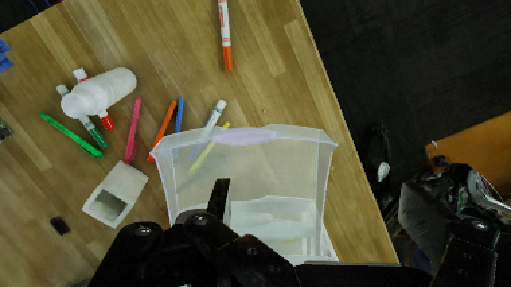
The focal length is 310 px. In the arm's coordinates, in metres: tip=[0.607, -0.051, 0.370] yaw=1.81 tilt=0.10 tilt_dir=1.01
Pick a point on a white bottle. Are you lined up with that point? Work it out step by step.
White bottle: pixel (124, 80)
Where the gripper would land: (260, 70)
Offset right in the image ≈ -0.231 m
Offset up in the image ≈ -0.010 m
Image right, in the arm's axes = (cos(yaw), sin(yaw)) = (cos(1.81), sin(1.81)) = (-0.237, 0.972)
Image up, in the arm's axes = (-sin(yaw), cos(yaw)) = (-0.972, -0.237)
Move = offset right * image right + offset up * image up = -0.231 * (-0.237, 0.972) + (-0.010) * (-0.972, -0.237) = (0.064, -0.222) m
New position = tip + move = (0.607, -0.051) + (0.064, -0.222) = (0.671, -0.273) m
Distance to move = sqrt(0.064^2 + (-0.222)^2) = 0.231 m
Lined up (within 0.02 m)? 0.231 >= 0.02, so no
